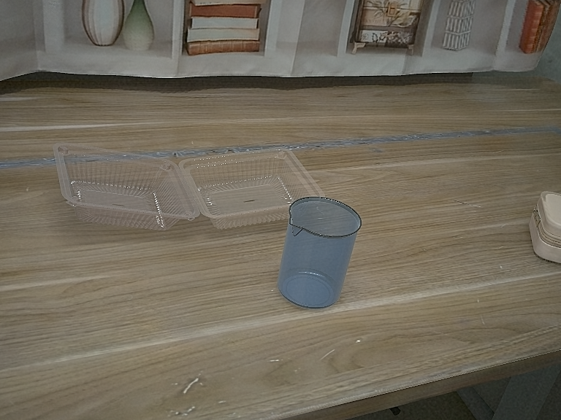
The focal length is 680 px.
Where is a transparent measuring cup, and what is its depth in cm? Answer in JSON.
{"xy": [313, 273], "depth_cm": 66.5}
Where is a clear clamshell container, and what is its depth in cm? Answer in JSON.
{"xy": [219, 184], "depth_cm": 87.3}
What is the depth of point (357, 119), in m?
1.150
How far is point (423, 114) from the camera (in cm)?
121.8
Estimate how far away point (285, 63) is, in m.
1.169
